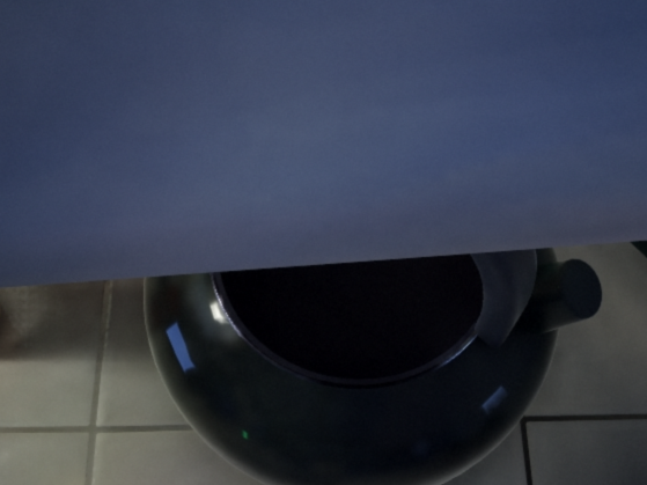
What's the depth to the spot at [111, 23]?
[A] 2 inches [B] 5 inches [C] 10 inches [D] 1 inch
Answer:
[C]
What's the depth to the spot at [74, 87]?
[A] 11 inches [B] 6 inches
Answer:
[A]
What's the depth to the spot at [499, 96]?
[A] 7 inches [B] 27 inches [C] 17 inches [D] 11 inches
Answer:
[D]
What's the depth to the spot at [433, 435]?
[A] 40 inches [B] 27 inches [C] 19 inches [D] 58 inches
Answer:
[C]
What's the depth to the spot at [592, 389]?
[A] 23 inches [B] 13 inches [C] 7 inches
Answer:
[A]
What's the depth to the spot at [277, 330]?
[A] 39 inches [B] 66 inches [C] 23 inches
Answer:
[C]
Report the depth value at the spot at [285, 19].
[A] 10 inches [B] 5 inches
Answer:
[A]
